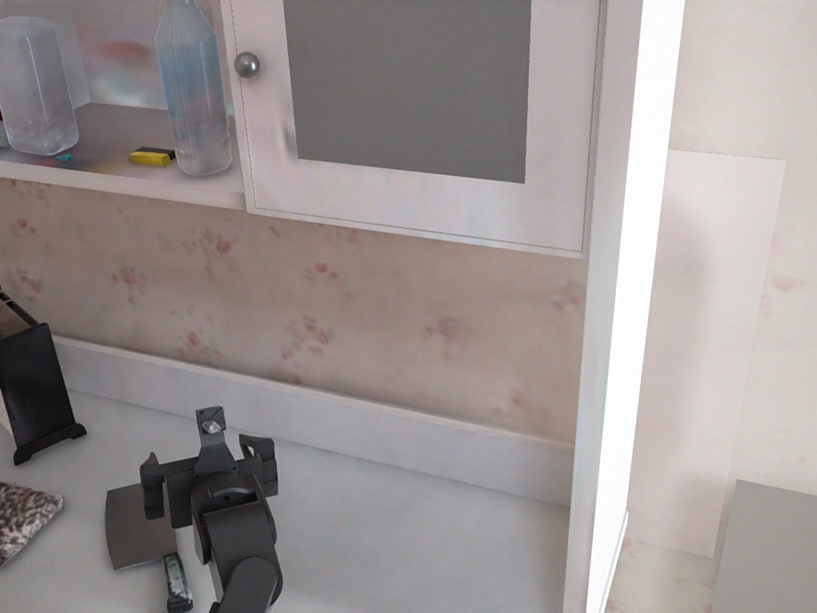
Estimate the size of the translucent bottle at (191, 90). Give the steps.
True span ~ 17.3 cm
Endpoints: (181, 7), (203, 175)
Span in pixels = sqrt((203 - 181)**2 + (175 - 7)**2) = 169 px
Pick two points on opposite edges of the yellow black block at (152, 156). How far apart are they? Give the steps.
True span ~ 5.0 cm
Endpoints: (130, 154), (174, 158)
Span in pixels = sqrt((174 - 130)**2 + (158 - 154)**2) = 44 px
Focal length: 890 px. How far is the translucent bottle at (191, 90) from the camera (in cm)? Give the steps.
Depth = focal length * true span / span in pixels = 890 * 17.3 / 169 = 91.1 cm
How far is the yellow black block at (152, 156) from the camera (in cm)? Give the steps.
Depth = focal length * true span / span in pixels = 890 * 5.0 / 44 = 101.1 cm
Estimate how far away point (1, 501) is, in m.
1.260
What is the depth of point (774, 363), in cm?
106.9
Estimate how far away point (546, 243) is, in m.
0.801
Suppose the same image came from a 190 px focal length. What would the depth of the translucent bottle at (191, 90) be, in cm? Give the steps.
Depth = focal length * true span / span in pixels = 190 * 17.3 / 169 = 19.4 cm
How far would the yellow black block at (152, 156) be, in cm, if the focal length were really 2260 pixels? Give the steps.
Depth = focal length * true span / span in pixels = 2260 * 5.0 / 44 = 256.8 cm
